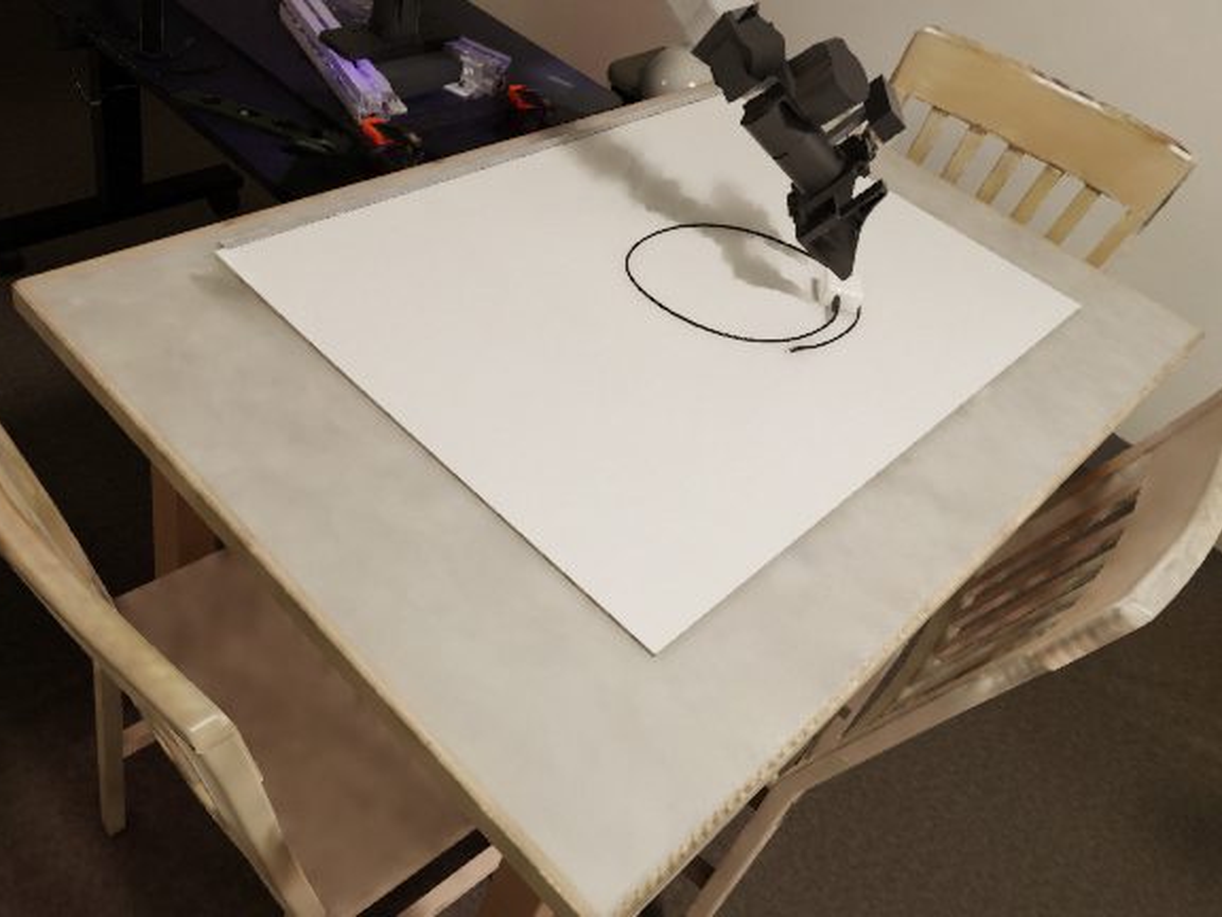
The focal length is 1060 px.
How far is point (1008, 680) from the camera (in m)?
0.887
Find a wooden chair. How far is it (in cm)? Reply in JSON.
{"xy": [217, 654], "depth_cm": 109.1}
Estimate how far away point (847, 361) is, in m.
1.151
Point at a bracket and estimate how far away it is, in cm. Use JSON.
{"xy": [232, 109], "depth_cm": 130.3}
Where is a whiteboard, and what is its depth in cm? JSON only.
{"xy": [444, 281], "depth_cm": 110.0}
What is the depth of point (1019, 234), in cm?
147.1
